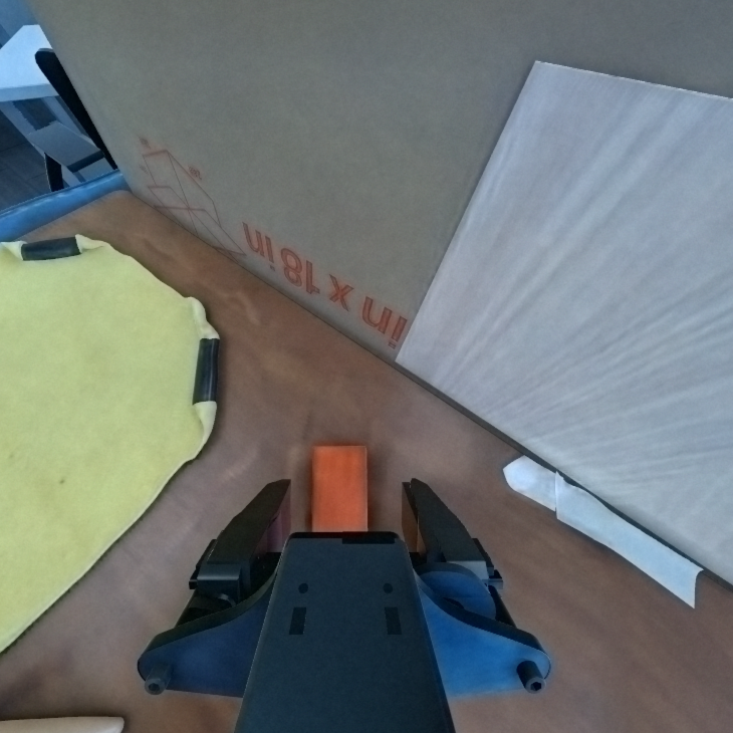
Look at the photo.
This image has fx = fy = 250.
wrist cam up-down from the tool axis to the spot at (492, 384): 2 inches up
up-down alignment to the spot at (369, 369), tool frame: 2 inches up
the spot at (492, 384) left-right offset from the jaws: 3 inches to the right
